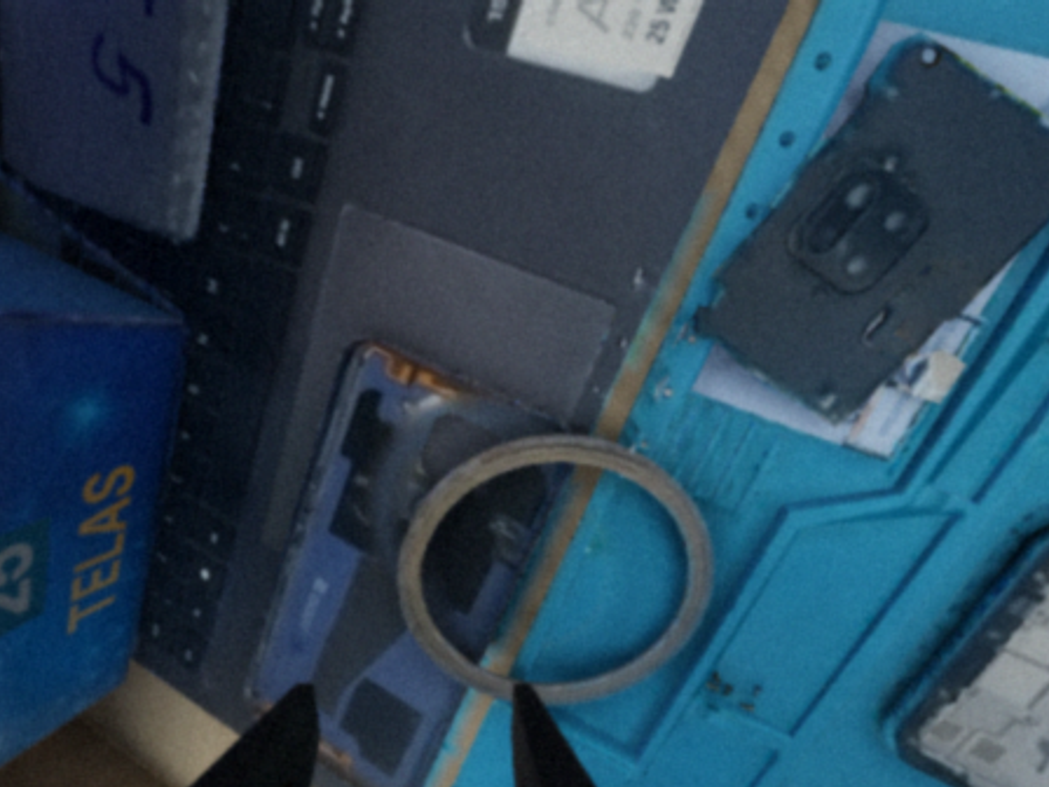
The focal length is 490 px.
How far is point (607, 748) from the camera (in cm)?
15.9
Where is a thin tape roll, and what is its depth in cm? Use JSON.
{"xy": [455, 666], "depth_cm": 15.1}
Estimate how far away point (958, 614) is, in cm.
12.4
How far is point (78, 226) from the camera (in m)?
0.18
